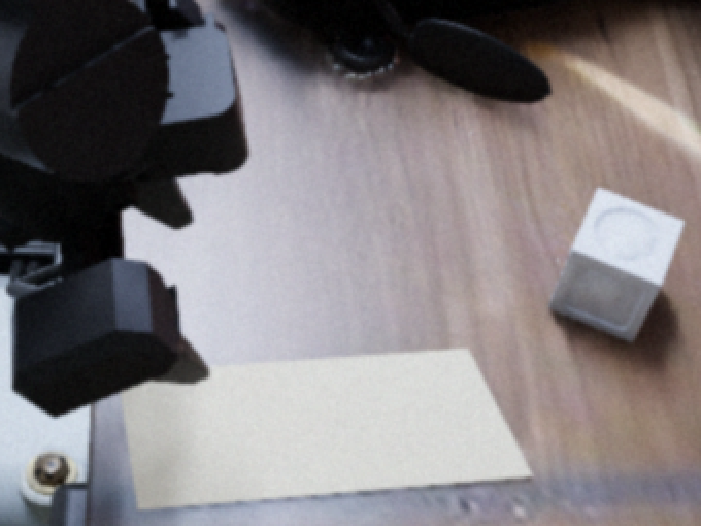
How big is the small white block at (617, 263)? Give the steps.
True size ≈ 7.3 cm
Opposite edges: (592, 325), (642, 204)
Apparent size = √((642 − 592)² + (325 − 204)²) = 131 px
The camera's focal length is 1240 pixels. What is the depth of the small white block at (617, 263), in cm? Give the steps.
Depth = focal length × true size / apparent size = 1240 × 7.3 / 131 = 69.1 cm
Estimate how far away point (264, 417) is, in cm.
64.7
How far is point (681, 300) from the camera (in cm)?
74.1
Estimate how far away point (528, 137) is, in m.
0.792
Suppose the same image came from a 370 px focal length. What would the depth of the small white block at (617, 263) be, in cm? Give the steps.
Depth = focal length × true size / apparent size = 370 × 7.3 / 131 = 20.6 cm
